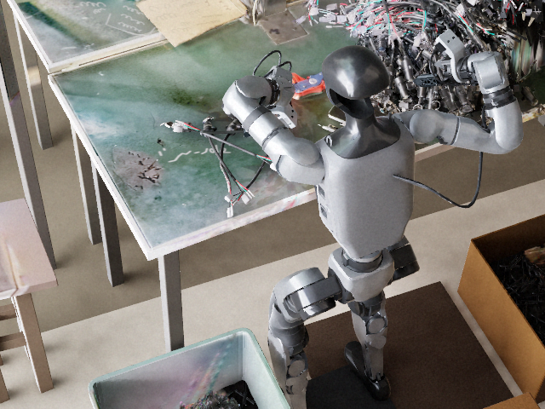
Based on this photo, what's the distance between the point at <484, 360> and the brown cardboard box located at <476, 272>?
0.26 metres.
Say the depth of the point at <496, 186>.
3.53 metres.
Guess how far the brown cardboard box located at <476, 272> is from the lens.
3.06 metres.
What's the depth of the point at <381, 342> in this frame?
2.85 metres.
